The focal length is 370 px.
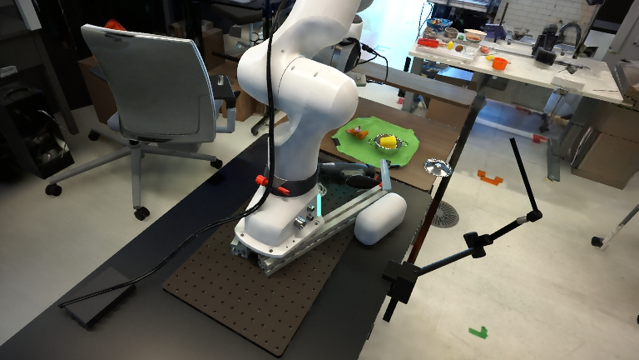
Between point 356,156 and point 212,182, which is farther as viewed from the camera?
point 356,156

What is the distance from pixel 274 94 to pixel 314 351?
502mm

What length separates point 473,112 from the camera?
144.6cm

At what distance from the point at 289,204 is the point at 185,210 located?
0.351m

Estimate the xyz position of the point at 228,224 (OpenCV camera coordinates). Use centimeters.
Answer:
(-23.4, 11.4, 94.6)

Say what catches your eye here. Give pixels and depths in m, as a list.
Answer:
- white rounded capsule (371, 222): 0.882 m
- silver pot lid (435, 170): 1.259 m

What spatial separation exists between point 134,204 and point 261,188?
1.319 metres

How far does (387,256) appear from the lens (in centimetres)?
91.9

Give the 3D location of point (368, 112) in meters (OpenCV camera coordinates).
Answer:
(0.203, -0.279, 1.536)

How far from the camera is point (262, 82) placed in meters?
0.679

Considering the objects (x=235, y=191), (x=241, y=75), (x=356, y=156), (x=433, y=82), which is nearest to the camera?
(x=241, y=75)

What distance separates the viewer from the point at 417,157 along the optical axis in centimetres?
131.7

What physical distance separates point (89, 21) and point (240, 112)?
111.5 centimetres

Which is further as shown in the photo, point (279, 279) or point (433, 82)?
point (433, 82)

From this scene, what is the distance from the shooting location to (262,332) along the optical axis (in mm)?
736

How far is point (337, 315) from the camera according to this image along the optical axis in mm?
789

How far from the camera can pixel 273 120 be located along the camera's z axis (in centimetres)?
70.5

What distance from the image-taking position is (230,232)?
92.6cm
